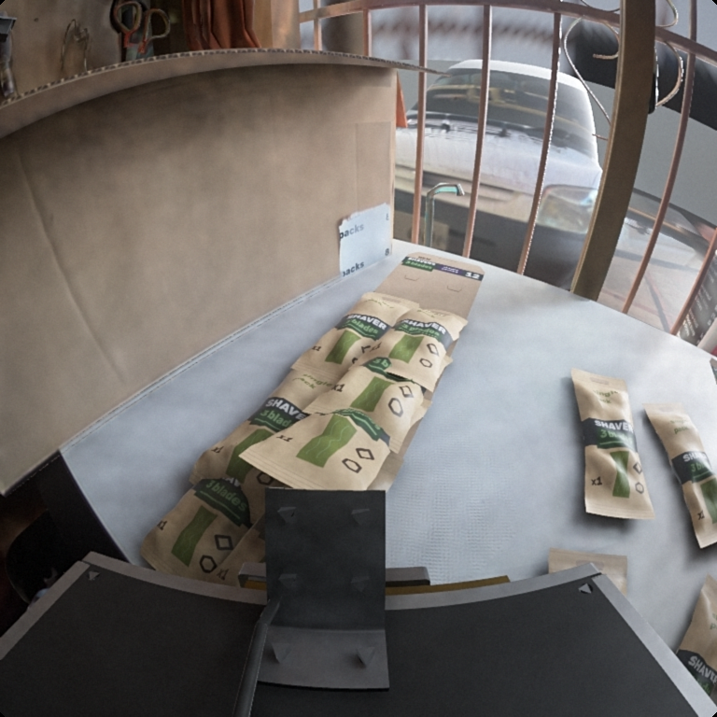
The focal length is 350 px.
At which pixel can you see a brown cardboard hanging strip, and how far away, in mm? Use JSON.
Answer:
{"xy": [417, 282], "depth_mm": 421}

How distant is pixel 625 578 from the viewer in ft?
0.48

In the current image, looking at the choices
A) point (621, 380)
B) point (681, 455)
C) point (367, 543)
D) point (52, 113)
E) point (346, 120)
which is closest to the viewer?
point (367, 543)

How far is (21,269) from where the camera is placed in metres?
0.15

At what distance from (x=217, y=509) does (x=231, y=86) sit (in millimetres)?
309

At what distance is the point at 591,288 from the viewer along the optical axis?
0.40m

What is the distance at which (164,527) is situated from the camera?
0.576 ft

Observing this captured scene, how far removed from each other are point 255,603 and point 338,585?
0.084ft

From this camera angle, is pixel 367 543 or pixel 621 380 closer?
pixel 367 543

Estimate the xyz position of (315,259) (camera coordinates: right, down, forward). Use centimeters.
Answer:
(-4.9, -11.1, 37.5)

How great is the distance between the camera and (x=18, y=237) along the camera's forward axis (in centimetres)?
14.3

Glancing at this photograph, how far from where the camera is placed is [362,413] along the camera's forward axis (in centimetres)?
20.9

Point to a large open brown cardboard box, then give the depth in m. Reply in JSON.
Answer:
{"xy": [119, 249], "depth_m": 0.210}

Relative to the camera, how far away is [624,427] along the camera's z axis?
0.22 m

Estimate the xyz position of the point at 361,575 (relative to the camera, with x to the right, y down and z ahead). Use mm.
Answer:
(1, 48, 67)

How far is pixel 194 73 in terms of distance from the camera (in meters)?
0.18

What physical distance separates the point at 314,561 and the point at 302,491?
0.02m

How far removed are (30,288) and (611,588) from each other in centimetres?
34.0

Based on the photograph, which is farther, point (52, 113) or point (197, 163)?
point (197, 163)
